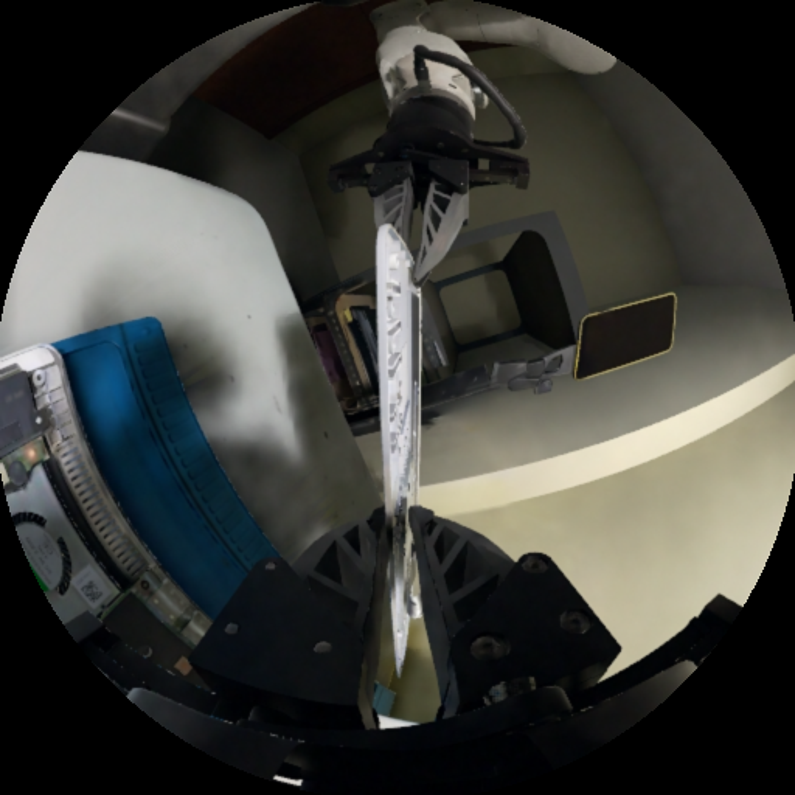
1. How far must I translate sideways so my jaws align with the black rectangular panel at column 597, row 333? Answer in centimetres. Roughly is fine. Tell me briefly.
Probably 23 centimeters right.
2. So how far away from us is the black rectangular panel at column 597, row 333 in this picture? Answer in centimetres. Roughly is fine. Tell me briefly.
I'd say 26 centimeters.
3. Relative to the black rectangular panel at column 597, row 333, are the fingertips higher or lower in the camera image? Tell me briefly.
In the camera image, the fingertips appear lower than the black rectangular panel at column 597, row 333.
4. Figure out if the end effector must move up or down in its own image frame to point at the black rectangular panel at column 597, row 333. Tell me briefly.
Head up to aim at the black rectangular panel at column 597, row 333.
